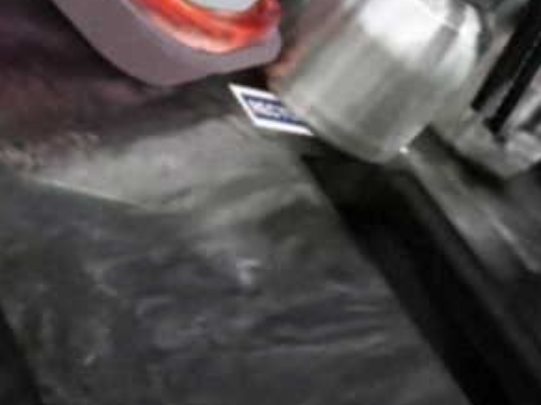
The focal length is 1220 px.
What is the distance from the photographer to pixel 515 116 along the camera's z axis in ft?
3.08

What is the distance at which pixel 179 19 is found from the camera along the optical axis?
2.098 ft

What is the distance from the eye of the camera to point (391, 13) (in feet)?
2.48

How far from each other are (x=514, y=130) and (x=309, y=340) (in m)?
0.39

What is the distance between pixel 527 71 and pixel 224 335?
0.42 meters

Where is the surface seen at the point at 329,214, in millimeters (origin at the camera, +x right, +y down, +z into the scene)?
(35, 7, 732)

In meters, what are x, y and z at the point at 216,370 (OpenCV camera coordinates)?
(-0.024, 0.073, 0.540)

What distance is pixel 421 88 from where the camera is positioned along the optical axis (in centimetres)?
77.9

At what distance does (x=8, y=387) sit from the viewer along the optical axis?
462 mm

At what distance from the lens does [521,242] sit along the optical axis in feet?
3.02

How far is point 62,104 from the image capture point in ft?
1.99

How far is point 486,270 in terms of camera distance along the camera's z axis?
2.752 feet
